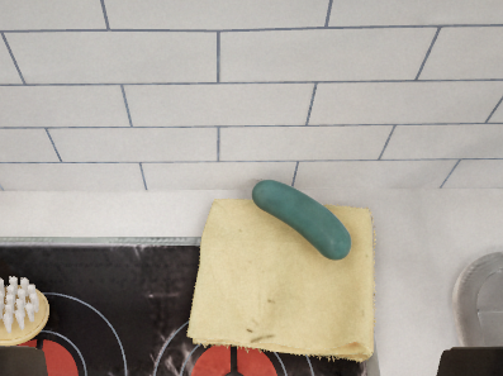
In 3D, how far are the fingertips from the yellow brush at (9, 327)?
approximately 245 mm
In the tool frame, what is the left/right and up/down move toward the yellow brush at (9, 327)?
116 mm to the left, 132 mm down
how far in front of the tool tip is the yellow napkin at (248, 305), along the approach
approximately 193 mm
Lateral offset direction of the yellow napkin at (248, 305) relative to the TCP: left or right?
right
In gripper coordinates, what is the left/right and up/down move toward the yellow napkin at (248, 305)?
18 mm to the right, 135 mm down
